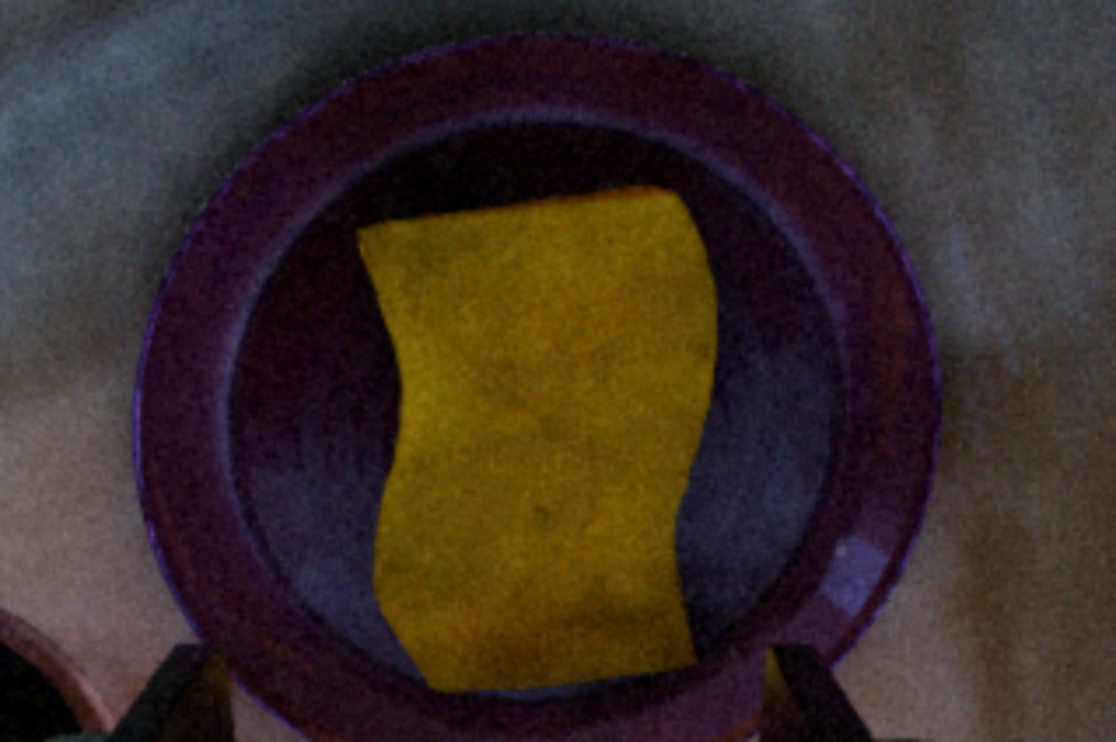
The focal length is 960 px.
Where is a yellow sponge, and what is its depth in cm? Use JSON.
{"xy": [502, 372], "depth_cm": 20.2}
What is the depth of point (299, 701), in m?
0.230
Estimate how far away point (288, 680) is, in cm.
23.1
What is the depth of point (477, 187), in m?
0.207
